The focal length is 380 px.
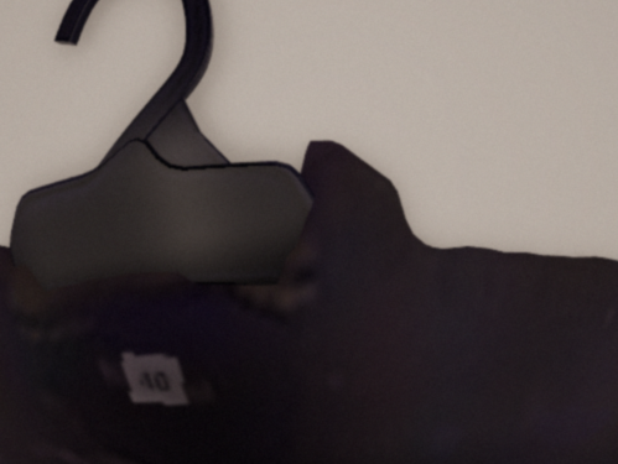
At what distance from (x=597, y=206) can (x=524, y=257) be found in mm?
45

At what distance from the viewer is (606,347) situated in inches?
4.87

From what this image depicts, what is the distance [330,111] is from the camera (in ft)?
0.400

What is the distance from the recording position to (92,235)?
116 millimetres

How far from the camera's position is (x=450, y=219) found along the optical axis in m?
0.127

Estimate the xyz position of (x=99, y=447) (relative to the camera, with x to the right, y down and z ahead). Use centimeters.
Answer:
(-8.7, 8.6, 12.4)

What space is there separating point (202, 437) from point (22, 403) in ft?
0.278

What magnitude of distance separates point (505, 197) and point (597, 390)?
9.9 centimetres

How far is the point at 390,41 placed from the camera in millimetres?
119

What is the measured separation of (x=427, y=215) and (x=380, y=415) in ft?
0.236

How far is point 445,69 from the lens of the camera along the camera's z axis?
4.74 inches

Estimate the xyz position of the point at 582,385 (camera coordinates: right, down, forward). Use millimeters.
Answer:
(118, 62, 125)

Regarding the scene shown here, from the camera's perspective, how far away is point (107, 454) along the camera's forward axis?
0.124 metres

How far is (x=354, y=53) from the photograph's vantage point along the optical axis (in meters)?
0.119
